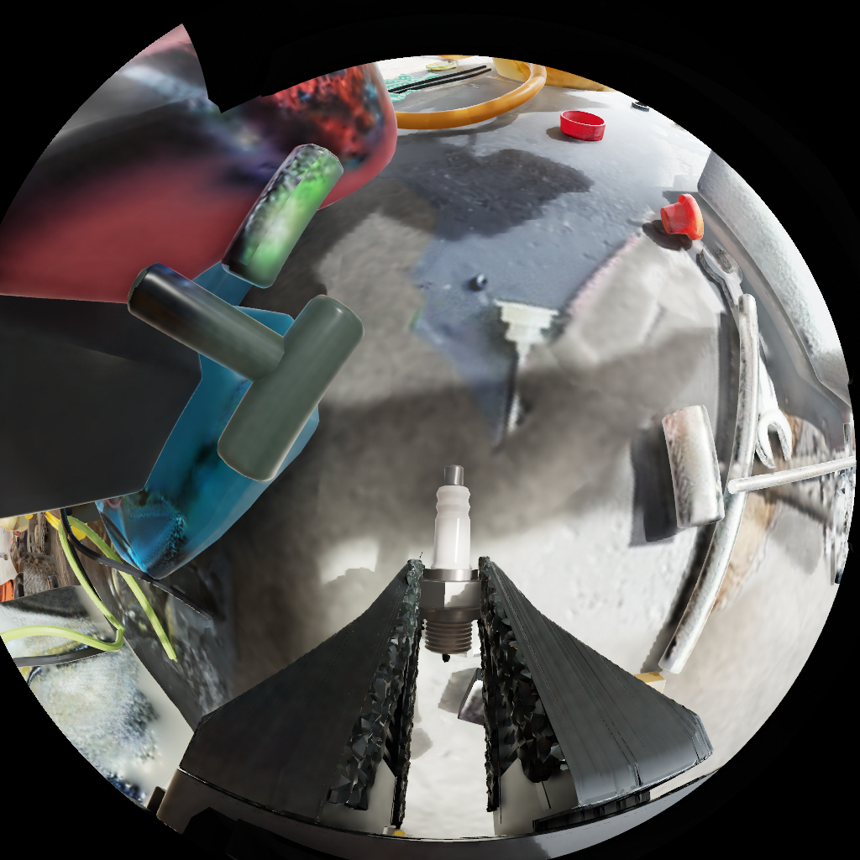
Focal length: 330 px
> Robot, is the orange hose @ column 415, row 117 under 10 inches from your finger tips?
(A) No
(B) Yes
(A)
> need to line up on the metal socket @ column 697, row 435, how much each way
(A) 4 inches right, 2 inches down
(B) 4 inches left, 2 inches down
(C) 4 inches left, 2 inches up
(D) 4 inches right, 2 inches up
(D)
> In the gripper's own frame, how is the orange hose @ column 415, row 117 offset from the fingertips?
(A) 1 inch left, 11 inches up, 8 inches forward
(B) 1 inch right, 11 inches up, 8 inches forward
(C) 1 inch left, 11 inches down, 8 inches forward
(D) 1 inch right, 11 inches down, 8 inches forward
(A)
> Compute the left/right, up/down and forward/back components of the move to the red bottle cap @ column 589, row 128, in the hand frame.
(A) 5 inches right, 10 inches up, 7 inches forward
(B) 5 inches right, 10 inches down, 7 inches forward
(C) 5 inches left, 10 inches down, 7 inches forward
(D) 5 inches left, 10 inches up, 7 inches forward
(A)
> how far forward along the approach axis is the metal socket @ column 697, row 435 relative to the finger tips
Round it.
1 inch
